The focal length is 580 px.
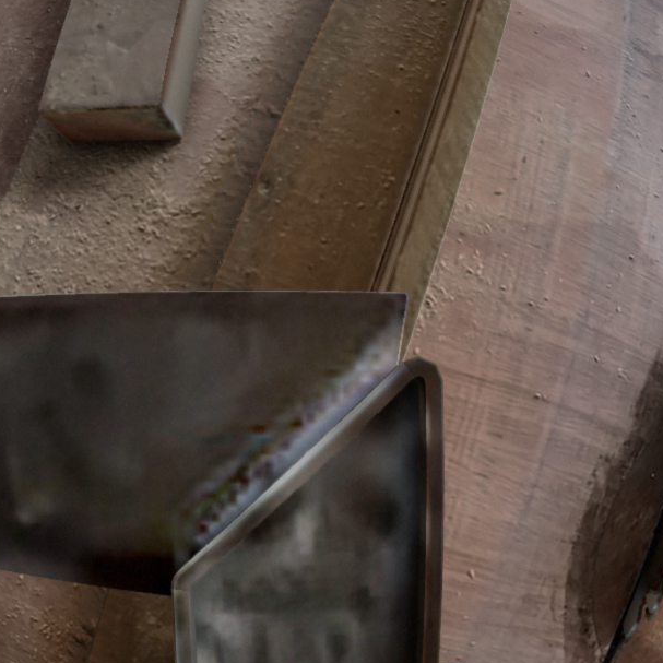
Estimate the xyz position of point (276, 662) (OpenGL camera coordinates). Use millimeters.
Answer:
(-8, -49, -75)

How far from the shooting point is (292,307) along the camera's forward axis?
0.087 m

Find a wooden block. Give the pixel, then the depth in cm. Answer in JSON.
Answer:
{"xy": [135, 91], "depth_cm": 21.1}

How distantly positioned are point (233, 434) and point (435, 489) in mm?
30

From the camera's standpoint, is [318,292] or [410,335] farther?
[410,335]

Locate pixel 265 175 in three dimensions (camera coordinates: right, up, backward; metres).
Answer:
(-0.024, 0.058, -0.207)

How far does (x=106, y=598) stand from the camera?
0.185 meters

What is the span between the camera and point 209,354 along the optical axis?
0.085 m

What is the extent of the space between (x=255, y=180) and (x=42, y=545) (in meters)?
0.156

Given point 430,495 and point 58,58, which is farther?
point 58,58

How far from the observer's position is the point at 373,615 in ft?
0.254

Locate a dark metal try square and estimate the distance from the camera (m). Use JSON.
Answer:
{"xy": [144, 407], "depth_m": 0.084}

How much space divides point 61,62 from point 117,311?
0.625 ft

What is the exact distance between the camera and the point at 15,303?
8.6cm

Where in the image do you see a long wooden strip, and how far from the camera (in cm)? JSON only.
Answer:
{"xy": [375, 26], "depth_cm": 21.6}

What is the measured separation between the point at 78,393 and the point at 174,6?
0.671 feet

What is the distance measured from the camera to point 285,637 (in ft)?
0.250

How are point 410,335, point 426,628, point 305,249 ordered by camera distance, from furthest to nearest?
point 305,249 > point 410,335 > point 426,628

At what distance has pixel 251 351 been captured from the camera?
3.37 inches

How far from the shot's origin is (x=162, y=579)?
0.261 ft
